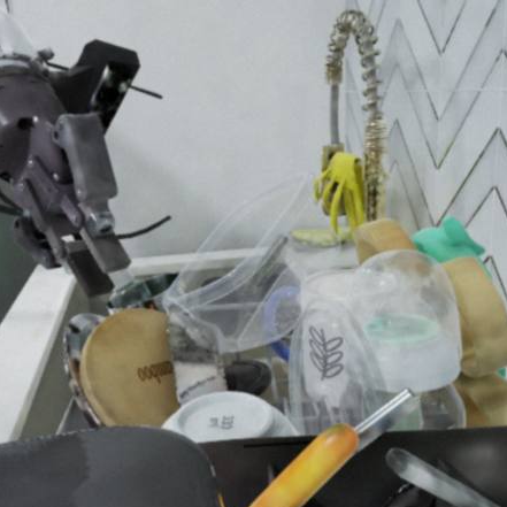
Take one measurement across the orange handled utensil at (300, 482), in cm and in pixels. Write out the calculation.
Actual span ≈ 1.3 cm
Opposite edges: (286, 468), (313, 494)
Span in pixels = √((313 - 286)² + (494 - 468)²) = 37 px
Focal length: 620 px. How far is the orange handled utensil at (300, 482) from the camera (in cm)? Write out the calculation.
Distance = focal length × actual span / span in pixels = 620 × 1.3 / 37 = 21.8 cm
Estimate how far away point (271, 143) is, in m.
1.229
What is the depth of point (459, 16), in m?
0.765
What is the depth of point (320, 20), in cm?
117.5
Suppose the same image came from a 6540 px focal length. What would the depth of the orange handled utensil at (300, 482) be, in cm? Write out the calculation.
Distance = focal length × actual span / span in pixels = 6540 × 1.3 / 37 = 229.8 cm
